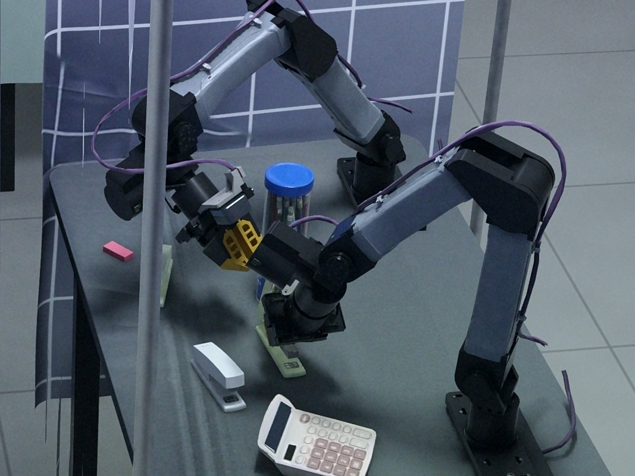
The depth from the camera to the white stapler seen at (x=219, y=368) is 3.12 m.
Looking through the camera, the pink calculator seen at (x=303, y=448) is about 3.03 m away.
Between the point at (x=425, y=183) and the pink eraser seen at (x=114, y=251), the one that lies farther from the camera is the pink eraser seen at (x=114, y=251).
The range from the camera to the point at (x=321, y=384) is 3.19 m.
